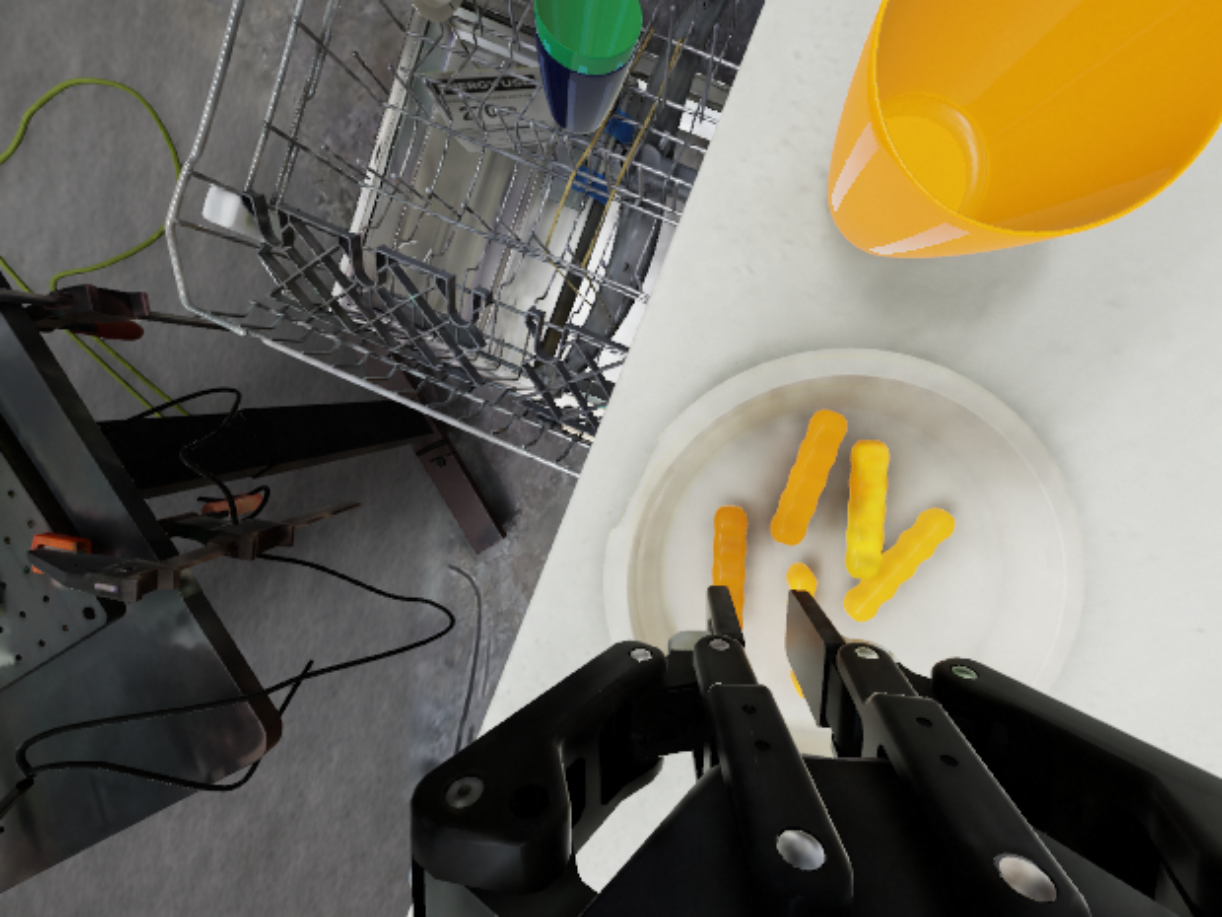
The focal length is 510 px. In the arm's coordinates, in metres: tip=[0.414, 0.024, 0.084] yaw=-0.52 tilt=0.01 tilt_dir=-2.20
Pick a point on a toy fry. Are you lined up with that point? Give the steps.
Toy fry: pixel (868, 503)
Going straight down, the gripper lands at: (740, 575)
Error right in the picture ~ 0.046 m
Error up in the picture ~ 0.030 m
Picture right, in the arm's axes = (cos(yaw), sin(yaw)) = (cos(-0.52), sin(-0.52)) = (0.868, -0.497)
Picture up, in the arm's axes = (-sin(yaw), cos(yaw)) = (0.497, 0.868)
Move = error right * picture right + error up * picture up = 0.046 * (0.868, -0.497) + 0.030 * (0.497, 0.868) = (0.055, 0.003) m
Target = tip + move = (0.414, 0.024) + (0.055, 0.003) = (0.469, 0.027) m
Length of the move = sqrt(0.055**2 + 0.003**2) = 0.055 m
Lined up (within 0.02 m)? 0.055 >= 0.02, so no
